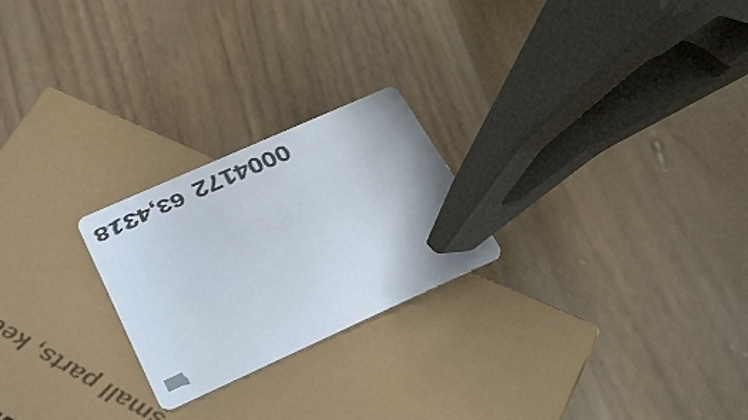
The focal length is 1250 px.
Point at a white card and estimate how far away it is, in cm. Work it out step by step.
Location: (294, 238)
Edges: (119, 317), (448, 167)
Apparent size = √((448 − 119)² + (317 − 167)²) = 362 px
Physical size ≈ 8.7 cm
Distance from the camera = focal length × physical size / apparent size = 1250 × 8.7 / 362 = 30.0 cm
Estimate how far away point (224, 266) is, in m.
0.292
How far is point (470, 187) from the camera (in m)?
0.230
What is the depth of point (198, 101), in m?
0.420
